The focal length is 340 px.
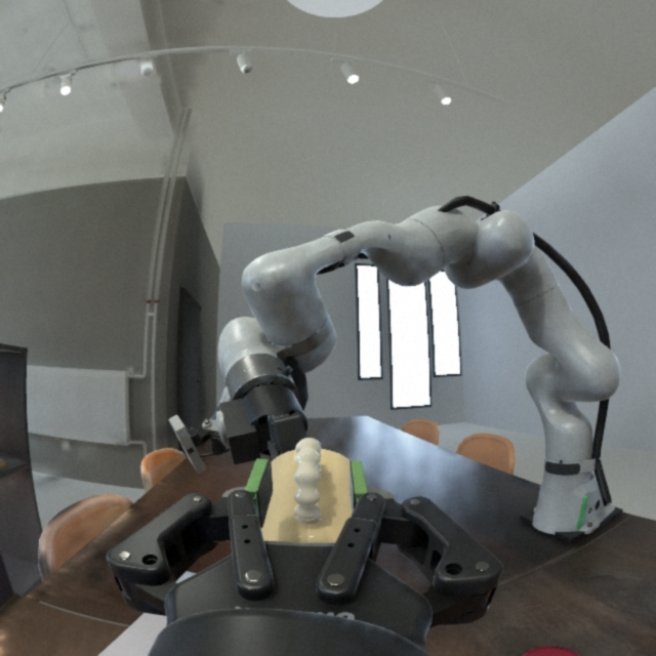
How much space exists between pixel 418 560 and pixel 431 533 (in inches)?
0.83

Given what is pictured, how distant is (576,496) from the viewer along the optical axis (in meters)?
0.497

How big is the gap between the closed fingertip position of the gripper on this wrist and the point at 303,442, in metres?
0.027

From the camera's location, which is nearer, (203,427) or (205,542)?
(205,542)

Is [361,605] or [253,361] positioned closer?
[361,605]

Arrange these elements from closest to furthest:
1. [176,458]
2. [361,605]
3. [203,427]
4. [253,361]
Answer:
[361,605] → [203,427] → [253,361] → [176,458]

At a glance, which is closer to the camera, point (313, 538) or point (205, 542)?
point (205, 542)

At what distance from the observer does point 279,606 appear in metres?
0.076

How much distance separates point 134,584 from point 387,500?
113 millimetres

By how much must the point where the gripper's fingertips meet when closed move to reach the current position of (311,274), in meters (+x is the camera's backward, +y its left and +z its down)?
(-0.245, 0.012, -0.154)

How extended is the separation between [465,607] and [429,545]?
0.032 metres

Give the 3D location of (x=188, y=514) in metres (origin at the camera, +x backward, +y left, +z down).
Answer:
(-0.118, 0.058, 0.078)

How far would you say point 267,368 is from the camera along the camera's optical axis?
40.4 centimetres

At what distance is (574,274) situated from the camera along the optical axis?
22.13 inches

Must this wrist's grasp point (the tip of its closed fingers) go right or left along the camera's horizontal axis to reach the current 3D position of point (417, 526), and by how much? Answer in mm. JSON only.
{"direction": "right", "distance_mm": 49}

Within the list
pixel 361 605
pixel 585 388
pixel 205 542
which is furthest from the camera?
pixel 585 388

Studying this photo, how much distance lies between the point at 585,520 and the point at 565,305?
0.459 meters

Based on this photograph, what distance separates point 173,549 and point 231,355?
349 mm

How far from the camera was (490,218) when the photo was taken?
0.520m

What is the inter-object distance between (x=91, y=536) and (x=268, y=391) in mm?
691

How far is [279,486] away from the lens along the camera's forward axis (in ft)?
0.735

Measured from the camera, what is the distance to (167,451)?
1.259 m

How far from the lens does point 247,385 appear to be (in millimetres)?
388

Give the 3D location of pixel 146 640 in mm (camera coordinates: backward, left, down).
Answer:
(-237, 217, 373)

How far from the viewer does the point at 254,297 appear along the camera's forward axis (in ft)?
1.366

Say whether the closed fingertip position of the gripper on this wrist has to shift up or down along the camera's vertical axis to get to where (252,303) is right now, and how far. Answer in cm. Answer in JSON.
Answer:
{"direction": "up", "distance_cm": 11.6}

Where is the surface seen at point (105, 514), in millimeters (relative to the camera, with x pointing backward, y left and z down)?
(-644, 572, 477)
